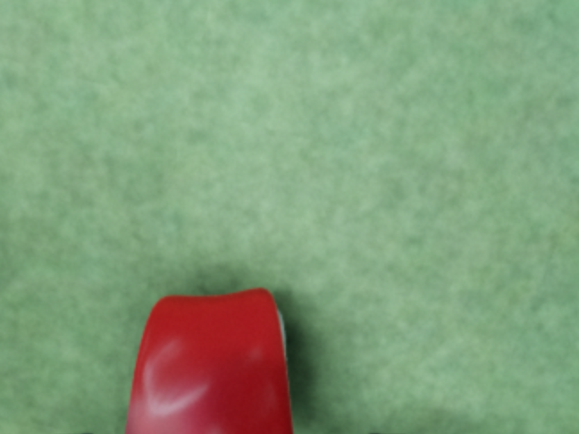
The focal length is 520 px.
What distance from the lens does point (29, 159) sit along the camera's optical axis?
0.101m

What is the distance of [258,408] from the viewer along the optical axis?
0.305 ft

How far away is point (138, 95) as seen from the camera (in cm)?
9.7

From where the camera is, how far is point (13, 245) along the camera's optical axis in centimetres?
10.7

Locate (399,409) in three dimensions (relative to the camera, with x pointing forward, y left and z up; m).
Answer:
(0.121, -0.025, -0.042)

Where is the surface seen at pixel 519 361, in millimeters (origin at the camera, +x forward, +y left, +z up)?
(117, -50, -31)

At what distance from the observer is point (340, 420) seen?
122mm

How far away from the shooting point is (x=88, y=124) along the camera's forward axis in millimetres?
99

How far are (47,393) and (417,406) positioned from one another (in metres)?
0.081

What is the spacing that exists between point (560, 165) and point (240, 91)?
6.4 centimetres

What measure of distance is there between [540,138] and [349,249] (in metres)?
0.043

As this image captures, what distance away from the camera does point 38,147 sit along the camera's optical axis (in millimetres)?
101

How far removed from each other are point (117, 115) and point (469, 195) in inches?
2.76

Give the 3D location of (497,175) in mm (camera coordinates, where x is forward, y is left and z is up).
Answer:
(102, -41, 8)

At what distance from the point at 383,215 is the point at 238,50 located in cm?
4.3

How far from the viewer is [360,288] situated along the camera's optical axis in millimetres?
110

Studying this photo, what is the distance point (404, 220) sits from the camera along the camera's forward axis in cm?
10.5
